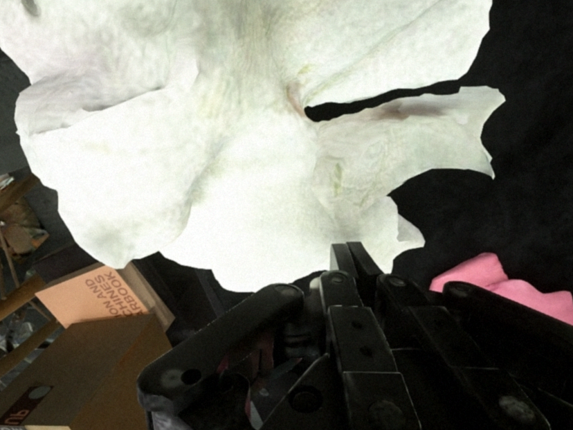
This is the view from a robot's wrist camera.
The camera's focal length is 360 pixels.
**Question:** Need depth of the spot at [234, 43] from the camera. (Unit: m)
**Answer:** It's 0.128 metres away.

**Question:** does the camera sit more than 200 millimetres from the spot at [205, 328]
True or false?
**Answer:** false

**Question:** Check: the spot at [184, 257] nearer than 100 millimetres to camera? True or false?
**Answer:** false

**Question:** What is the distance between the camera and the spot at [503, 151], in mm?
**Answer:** The camera is 191 millimetres from the spot at [503, 151].

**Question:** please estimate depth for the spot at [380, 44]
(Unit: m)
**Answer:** Roughly 0.160 metres.

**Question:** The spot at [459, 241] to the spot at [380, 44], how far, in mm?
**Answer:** Somewhere around 125 millimetres.

